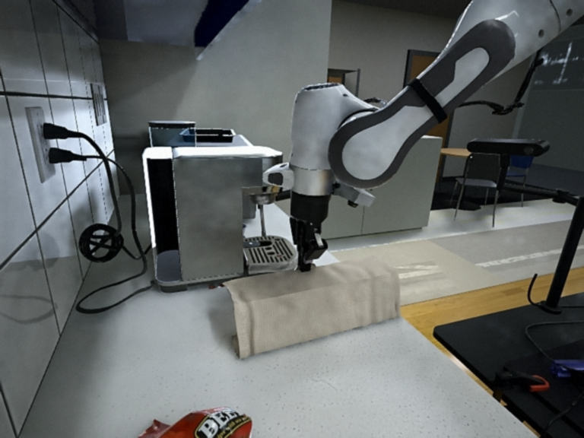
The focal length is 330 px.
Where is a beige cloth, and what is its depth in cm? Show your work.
Pixel: (333, 309)
Edges: (305, 271), (322, 336)
Apparent size = sqrt((322 - 305)^2 + (336 - 271)^2) = 67 px
True size: about 13.1 cm
Depth = focal length * true size / apparent size = 330 * 13.1 / 67 = 64.5 cm
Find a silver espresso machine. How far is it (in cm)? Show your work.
Pixel: (213, 177)
Edges: (212, 146), (215, 281)
Apparent size = sqrt((215 - 212)^2 + (281 - 146)^2) = 135 px
True size: about 30.2 cm
Depth = focal length * true size / apparent size = 330 * 30.2 / 135 = 73.8 cm
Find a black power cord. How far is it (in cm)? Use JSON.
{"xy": [86, 311], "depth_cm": 62.3}
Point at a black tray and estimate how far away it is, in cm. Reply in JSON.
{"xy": [228, 137], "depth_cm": 116.6}
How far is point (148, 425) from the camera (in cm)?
43.4
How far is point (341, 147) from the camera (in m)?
0.442
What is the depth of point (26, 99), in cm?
52.6
